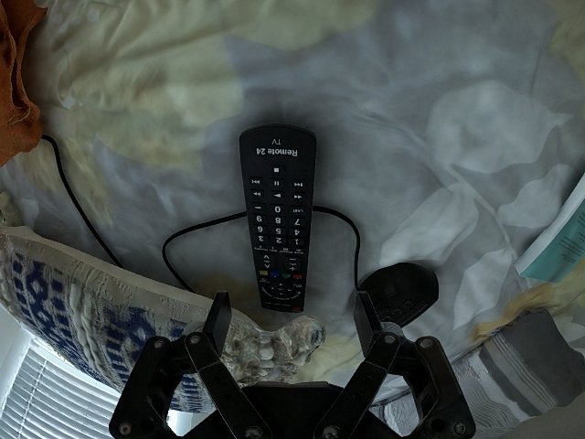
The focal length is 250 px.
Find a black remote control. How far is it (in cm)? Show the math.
Location: (288, 198)
Opposite edges: (247, 217), (311, 217)
Span in the image = 311 - 247 = 64 px
Physical span ≈ 4.9 cm
Distance from the camera = focal length * physical span / span in the image = 250 * 4.9 / 64 = 19.1 cm
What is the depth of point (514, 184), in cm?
16.9
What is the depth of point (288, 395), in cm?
8.3
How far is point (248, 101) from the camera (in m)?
0.149
